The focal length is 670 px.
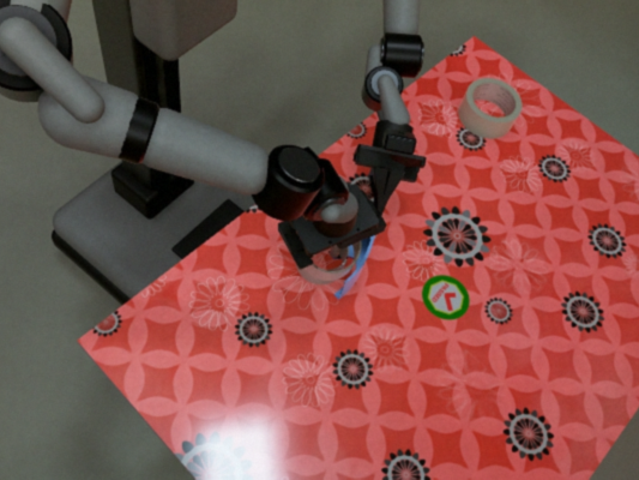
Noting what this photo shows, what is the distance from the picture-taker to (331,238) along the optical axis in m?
0.852

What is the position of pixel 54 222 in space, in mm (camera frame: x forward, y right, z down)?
(1619, -638, -42)

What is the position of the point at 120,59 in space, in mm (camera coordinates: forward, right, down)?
(1240, -367, -332)

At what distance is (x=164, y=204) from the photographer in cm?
164.1

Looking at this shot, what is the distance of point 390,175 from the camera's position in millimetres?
978

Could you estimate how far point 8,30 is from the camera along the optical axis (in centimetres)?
57.4

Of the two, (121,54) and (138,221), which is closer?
(121,54)

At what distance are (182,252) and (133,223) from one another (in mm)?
145

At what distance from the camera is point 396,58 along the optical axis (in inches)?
39.31

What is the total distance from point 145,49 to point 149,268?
565 millimetres

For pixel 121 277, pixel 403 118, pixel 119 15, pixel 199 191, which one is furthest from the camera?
pixel 199 191

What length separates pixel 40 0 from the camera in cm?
60.5

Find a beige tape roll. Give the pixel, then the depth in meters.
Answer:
(511, 106), 1.205 meters

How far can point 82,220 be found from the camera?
1611 millimetres

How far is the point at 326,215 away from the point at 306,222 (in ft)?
0.375

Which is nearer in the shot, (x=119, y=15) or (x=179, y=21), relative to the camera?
(x=179, y=21)

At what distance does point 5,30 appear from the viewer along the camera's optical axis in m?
0.574

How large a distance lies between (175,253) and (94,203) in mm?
242
